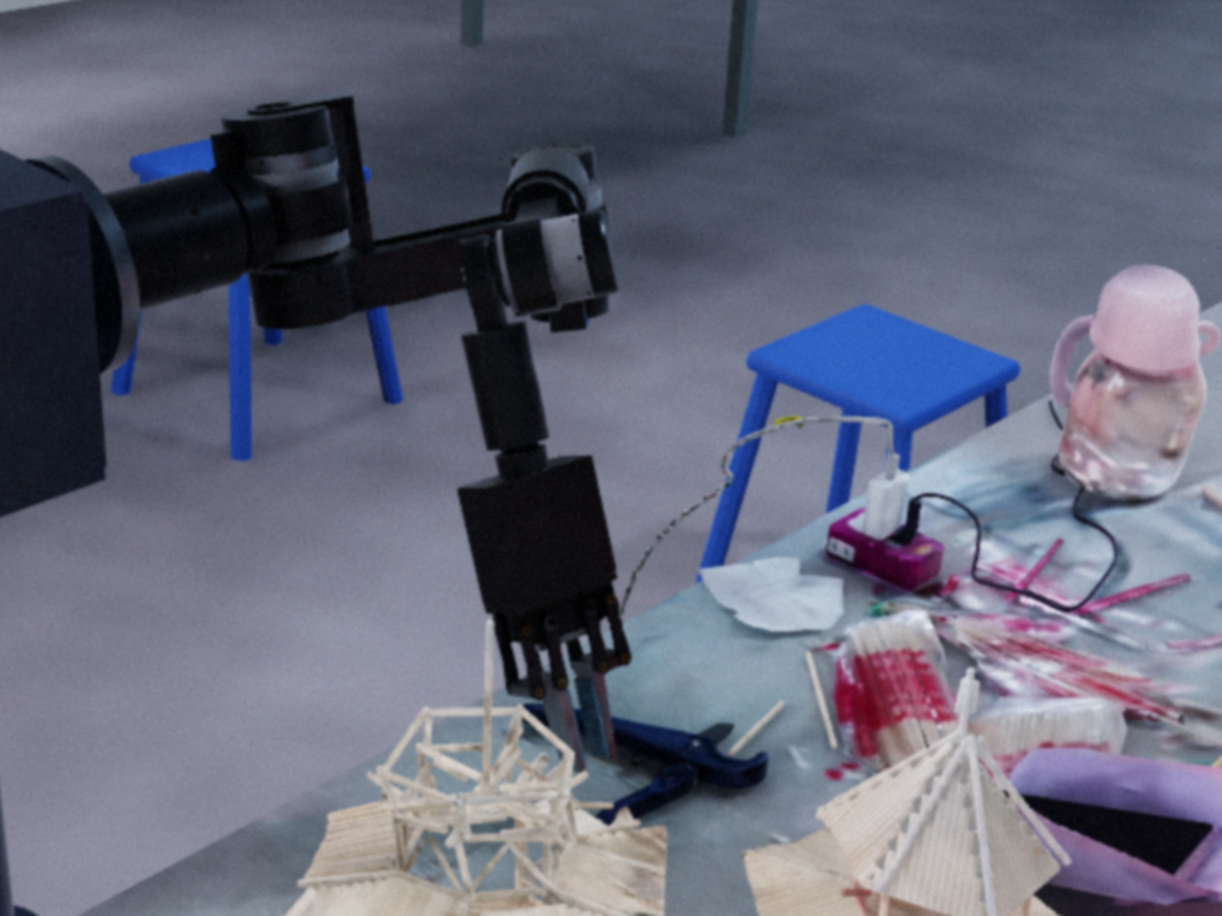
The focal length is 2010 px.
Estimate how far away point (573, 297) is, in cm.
140.1
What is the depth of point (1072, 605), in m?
1.797
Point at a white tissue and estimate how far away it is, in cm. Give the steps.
Position in the image: (780, 589)
Edges: (713, 595), (841, 595)
Size in the image = 841 - 713 = 128 px
Physical size: about 11.5 cm
Distance from the camera = focal length * physical size / size in the image = 2010 * 11.5 / 128 = 180.6 cm
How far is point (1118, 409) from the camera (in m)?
1.962
